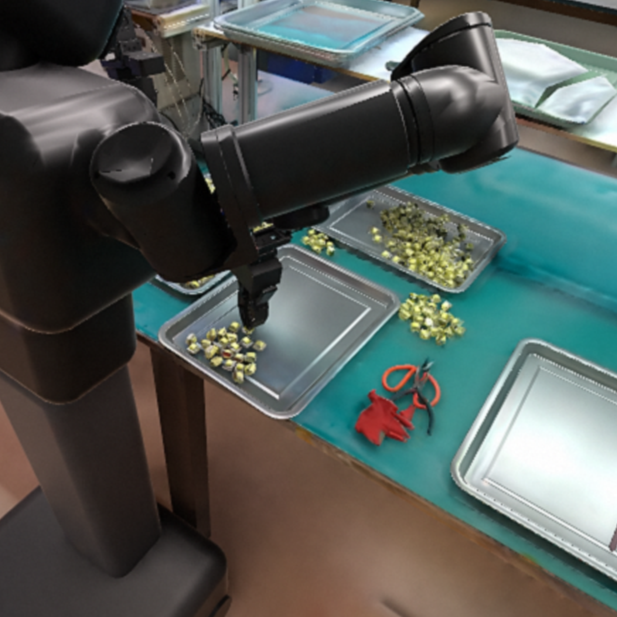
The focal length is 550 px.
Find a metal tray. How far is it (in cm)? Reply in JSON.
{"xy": [544, 476], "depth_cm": 79.6}
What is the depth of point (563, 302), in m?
1.092
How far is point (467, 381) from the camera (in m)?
0.924
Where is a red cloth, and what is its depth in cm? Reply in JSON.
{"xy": [385, 423], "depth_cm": 82.3}
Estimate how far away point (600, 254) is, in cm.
122.2
